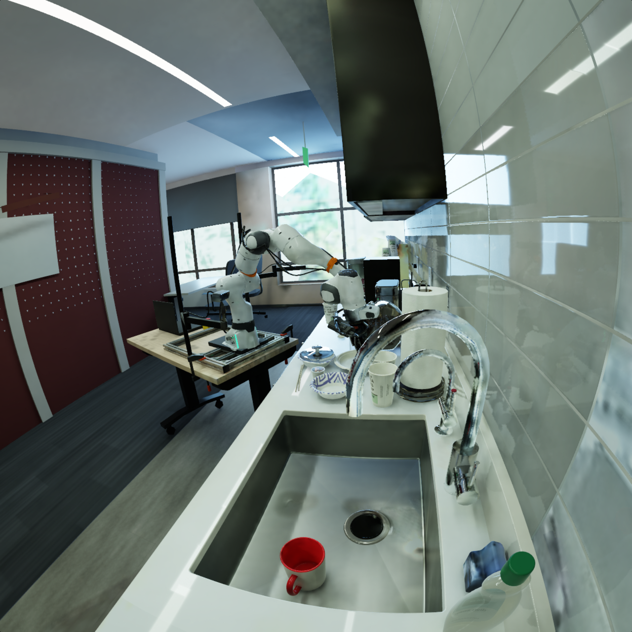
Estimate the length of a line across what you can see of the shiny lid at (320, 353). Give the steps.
Real size ~ 12.9 cm
Opposite edges: (301, 353), (334, 353)
Size in pixels = 334 - 301 = 33 px
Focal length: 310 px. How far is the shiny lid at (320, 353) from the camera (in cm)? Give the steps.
Depth = focal length * real size / size in pixels = 310 * 12.9 / 33 = 121.2 cm
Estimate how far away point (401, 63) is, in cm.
80.2
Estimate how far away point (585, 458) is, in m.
0.21
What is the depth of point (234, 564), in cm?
51.3
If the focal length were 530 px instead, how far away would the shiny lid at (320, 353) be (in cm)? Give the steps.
Depth = focal length * real size / size in pixels = 530 * 12.9 / 33 = 207.2 cm
